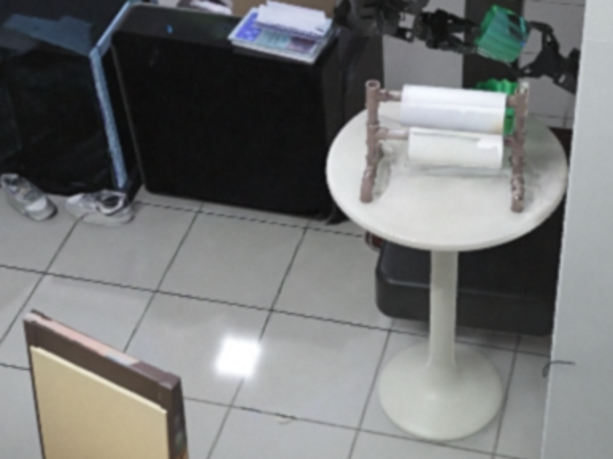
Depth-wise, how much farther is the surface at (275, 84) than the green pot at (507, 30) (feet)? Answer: 3.2 feet
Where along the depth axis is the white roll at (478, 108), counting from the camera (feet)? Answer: 9.0 feet
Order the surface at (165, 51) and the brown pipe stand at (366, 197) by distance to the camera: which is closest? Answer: the brown pipe stand at (366, 197)
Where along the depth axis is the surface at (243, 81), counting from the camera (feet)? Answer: 12.6 feet
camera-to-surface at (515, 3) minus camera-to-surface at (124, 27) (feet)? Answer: -2.2 feet
